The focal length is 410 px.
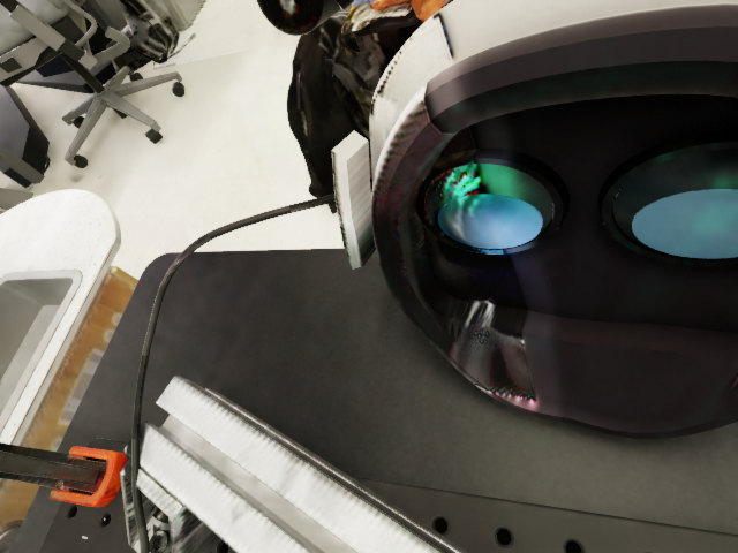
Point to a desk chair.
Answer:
(61, 32)

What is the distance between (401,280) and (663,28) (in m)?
0.110

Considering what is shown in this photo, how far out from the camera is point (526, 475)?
0.182 meters

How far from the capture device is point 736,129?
0.106m

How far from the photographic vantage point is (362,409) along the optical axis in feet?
0.719

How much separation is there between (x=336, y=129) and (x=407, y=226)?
42.54 inches

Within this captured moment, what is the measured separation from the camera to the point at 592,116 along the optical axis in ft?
0.390

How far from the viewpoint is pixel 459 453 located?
19.5 centimetres

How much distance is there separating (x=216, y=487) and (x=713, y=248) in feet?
0.639

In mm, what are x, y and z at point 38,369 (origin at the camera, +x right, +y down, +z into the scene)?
(-410, 115, 512)

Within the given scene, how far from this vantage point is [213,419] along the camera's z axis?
184 millimetres

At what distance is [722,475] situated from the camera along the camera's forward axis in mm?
162

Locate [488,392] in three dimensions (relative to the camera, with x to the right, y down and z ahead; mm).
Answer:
(55, 53, 189)

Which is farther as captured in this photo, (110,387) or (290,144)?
(290,144)

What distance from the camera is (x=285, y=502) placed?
0.169m

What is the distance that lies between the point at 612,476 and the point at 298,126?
1.136 metres

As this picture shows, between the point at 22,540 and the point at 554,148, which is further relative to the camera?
the point at 22,540

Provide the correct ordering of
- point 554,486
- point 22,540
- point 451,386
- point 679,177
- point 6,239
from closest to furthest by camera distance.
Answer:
point 679,177 < point 554,486 < point 451,386 < point 22,540 < point 6,239
